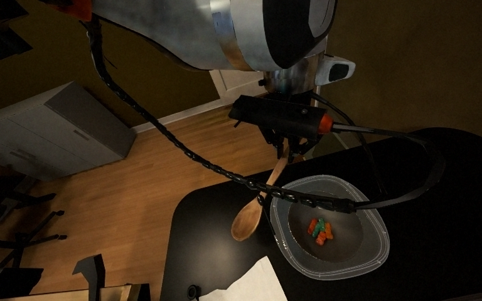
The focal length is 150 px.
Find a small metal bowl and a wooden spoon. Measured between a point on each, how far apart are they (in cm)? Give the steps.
Small metal bowl: at (299, 220), depth: about 33.1 cm
Wooden spoon: at (248, 212), depth: about 31.7 cm
Difference in the image plane: about 11.3 cm
Depth difference = 33.1 - 31.7 = 1.4 cm
Distance = sqrt(difference in the image plane^2 + depth difference^2) = sqrt(11.3^2 + 1.4^2) = 11.4 cm
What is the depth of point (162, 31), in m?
0.15
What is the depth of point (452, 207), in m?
0.29
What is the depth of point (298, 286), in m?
0.28
